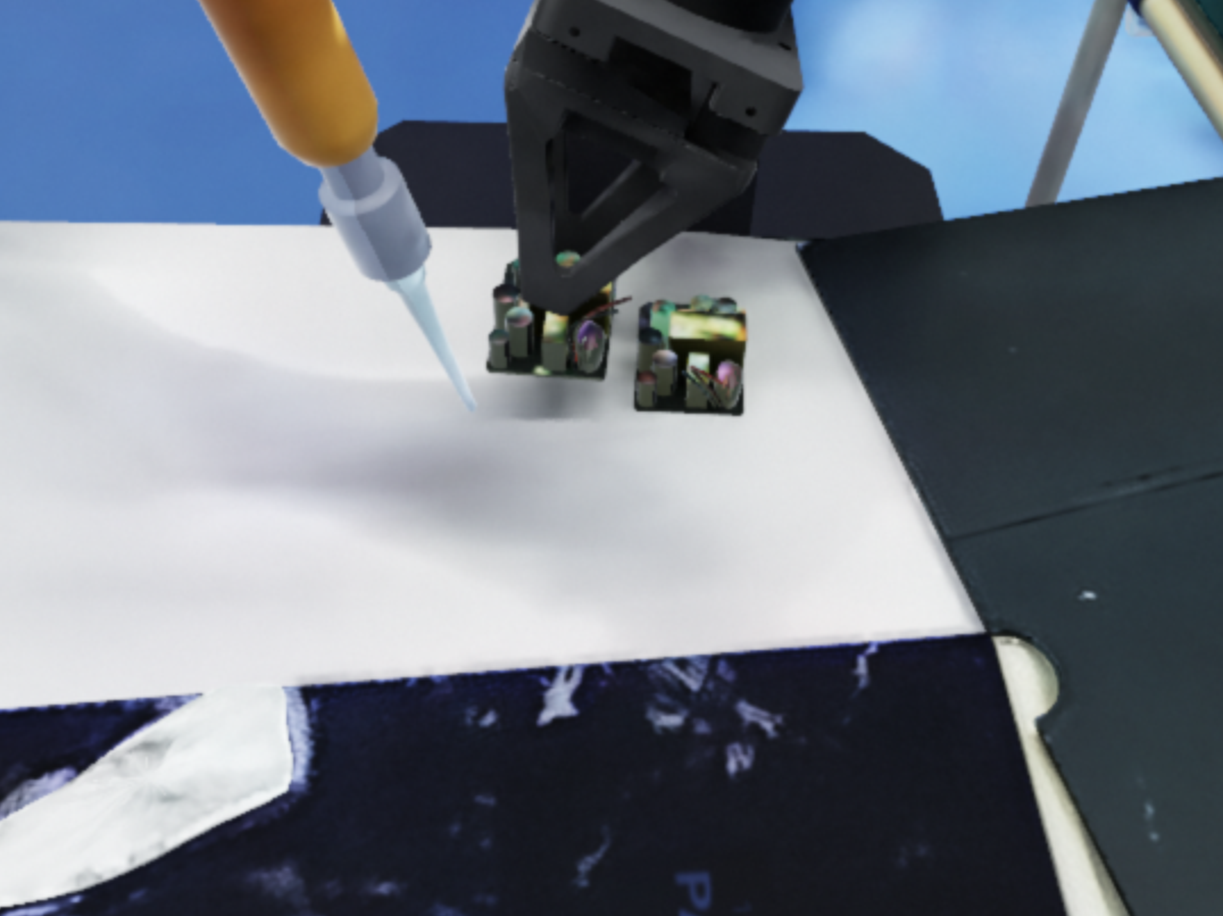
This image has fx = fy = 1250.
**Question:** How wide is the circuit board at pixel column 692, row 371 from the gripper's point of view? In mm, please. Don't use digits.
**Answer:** Thirty-five millimetres

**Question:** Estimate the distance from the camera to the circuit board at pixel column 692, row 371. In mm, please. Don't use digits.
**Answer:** Three hundred eighty-eight millimetres

